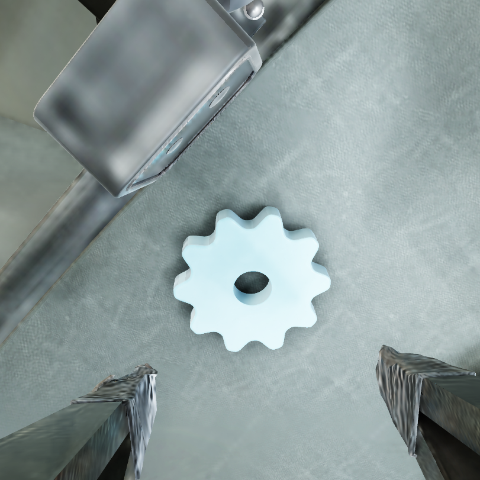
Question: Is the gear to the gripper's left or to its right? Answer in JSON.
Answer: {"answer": "left"}

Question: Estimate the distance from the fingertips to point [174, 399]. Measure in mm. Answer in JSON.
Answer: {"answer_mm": 72}

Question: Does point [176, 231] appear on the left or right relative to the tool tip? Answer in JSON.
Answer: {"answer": "left"}

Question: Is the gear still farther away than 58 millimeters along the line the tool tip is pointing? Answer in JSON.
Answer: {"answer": false}

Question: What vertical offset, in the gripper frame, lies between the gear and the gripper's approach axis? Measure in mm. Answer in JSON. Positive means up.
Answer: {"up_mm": 7}

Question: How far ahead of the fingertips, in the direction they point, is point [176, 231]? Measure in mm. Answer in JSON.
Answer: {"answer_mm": 43}

